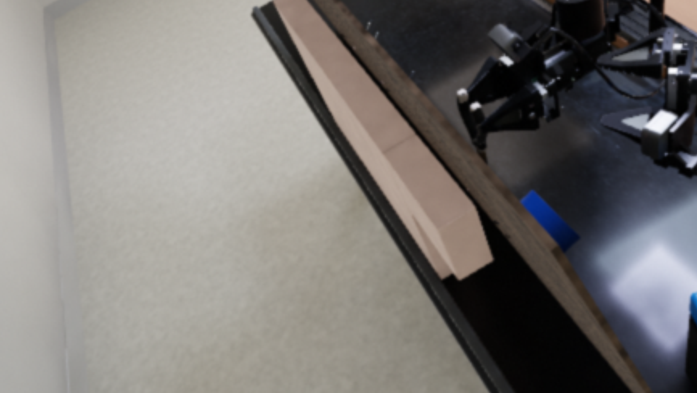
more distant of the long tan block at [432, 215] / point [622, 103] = point [622, 103]
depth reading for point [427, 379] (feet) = 6
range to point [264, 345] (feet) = 7
